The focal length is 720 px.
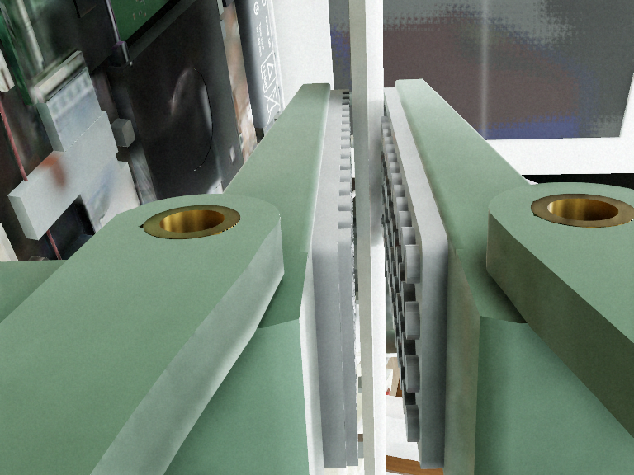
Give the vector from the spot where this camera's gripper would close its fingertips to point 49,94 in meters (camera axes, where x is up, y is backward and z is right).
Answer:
(0.025, -0.077, -0.081)

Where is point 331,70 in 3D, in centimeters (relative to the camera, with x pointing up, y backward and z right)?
(8.3, -35.8, 0.7)

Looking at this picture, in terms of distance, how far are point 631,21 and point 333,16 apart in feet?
0.450

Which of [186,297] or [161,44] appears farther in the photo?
[161,44]

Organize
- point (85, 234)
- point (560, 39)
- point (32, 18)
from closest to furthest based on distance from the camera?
point (32, 18)
point (85, 234)
point (560, 39)

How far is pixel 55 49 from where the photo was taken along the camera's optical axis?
198 millimetres

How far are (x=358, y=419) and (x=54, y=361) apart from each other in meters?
0.626

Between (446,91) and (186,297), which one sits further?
(446,91)

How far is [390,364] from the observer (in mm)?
1046

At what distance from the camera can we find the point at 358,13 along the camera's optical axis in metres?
0.095

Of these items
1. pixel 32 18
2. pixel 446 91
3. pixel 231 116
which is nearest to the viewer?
pixel 32 18

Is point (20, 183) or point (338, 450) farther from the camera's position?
point (20, 183)

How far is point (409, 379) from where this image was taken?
0.199 feet

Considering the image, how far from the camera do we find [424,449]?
0.201 ft

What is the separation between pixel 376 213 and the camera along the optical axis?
0.110 meters

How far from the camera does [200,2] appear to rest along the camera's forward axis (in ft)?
0.880

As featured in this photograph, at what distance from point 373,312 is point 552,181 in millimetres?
417

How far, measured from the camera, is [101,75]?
225 mm

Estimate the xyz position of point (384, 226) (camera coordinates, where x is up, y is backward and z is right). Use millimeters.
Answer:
(2, -108, 10)

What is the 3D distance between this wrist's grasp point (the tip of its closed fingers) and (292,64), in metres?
0.250

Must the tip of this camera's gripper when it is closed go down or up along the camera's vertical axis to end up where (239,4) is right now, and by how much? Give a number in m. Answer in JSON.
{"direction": "up", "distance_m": 0.087}

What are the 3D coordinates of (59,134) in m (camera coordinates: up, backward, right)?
(0.029, -0.203, -0.072)

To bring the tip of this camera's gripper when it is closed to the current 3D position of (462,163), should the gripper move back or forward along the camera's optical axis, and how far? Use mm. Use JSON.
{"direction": "back", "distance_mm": 49}

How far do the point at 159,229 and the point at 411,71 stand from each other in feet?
1.076

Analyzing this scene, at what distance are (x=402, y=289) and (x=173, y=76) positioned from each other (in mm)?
211

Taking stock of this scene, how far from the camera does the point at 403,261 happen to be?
0.061 m
